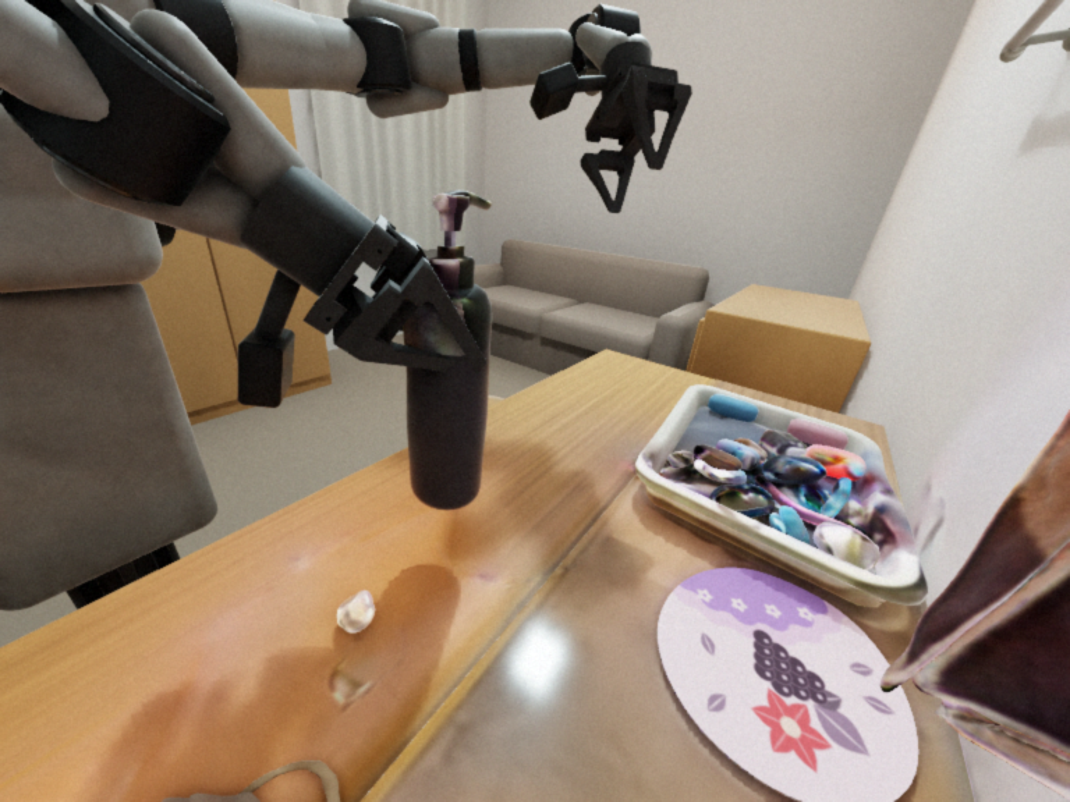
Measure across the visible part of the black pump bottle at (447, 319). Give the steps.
Physical span ≈ 22.5 cm
Opposite edges: (447, 192), (447, 510)
Span in pixels = 510 − 192 = 318 px
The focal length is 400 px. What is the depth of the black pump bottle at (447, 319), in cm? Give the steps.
Depth = focal length × physical span ÷ span in pixels = 400 × 22.5 ÷ 318 = 28.3 cm
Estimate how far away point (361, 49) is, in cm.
46.5
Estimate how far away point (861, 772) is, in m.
0.243
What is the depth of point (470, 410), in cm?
27.8
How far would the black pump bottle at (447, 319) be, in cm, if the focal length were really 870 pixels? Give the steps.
Depth = focal length × physical span ÷ span in pixels = 870 × 22.5 ÷ 318 = 61.6 cm
